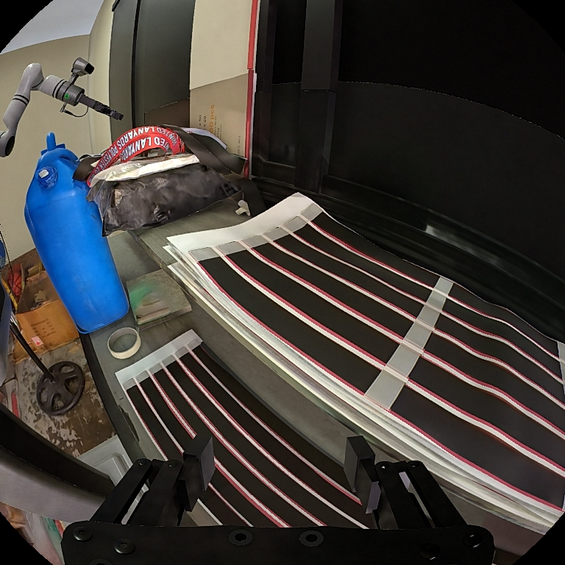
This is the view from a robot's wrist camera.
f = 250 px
camera proximity the stand fan at pixel (61, 382) vs the black plastic bag at pixel (187, 185):
The black plastic bag.
distant one of the blue plastic jerry can at pixel (62, 235), the cream masking tape roll at pixel (132, 352):
The cream masking tape roll.
the point at (221, 191) vs the point at (367, 474) closest:
The point at (367, 474).
measured depth of the point at (442, 447):
10 cm.
